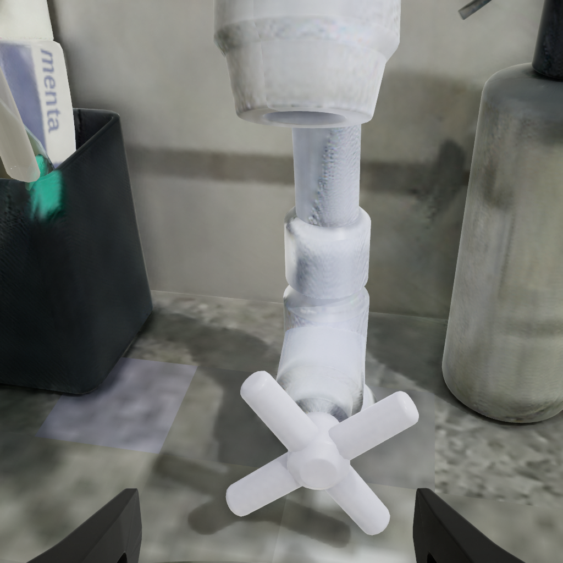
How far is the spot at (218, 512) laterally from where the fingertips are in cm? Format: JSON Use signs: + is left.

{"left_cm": 1.9}

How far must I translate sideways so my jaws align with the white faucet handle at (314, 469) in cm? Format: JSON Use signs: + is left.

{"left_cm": -1.0}

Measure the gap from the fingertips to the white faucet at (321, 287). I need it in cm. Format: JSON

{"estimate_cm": 7.0}

